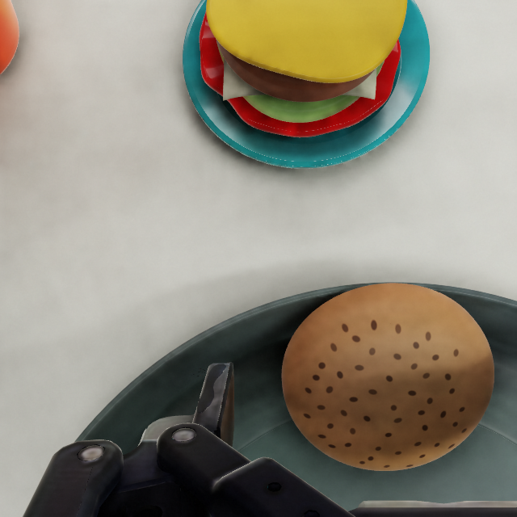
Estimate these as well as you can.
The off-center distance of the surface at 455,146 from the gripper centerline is 1.7 inches to the right.
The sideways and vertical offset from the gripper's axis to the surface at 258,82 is 1.4 inches to the left and 3.6 inches up.
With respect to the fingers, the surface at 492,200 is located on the right.
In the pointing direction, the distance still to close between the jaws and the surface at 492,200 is 2.2 inches.
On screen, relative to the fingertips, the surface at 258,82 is higher.
